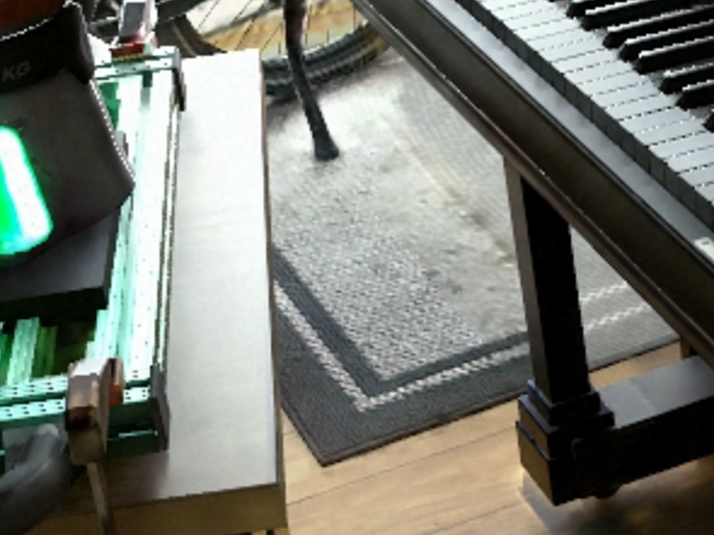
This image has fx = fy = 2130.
Input: distance from camera to the white piano key @ 582,76?
(a) 312 centimetres
(b) 609 centimetres
(c) 159 centimetres
(d) 81 centimetres
Output: (c)
Input: how far away is the spot at 441,468 from the camera in this shot
(a) 48 centimetres
(b) 84 centimetres
(c) 248 centimetres
(d) 144 centimetres
Output: (c)
Input: Tell me how far into the scene the spot at 102,262 sits, measured from the camera.
(a) 76 centimetres
(b) 136 centimetres
Output: (b)
Input: Judging from the image, how far is the white piano key @ 582,76 from the spot at 441,468?
(a) 97 centimetres
(b) 193 centimetres
Output: (a)
Input: How much is the distance from the spot at 102,262 to the spot at 584,262?
(a) 153 centimetres
(b) 311 centimetres
(c) 634 centimetres
Output: (a)
Input: Find out if the spot at 565,308 is farther than 400 centimetres from the camera
(a) Yes
(b) No
Output: (b)
Input: Distance of the spot at 465,194 from the lens?
(a) 547 centimetres
(b) 302 centimetres
Output: (b)
Input: Which of these two is further from the camera: the spot at 228,117, the spot at 584,262?
(a) the spot at 584,262
(b) the spot at 228,117
Output: (a)
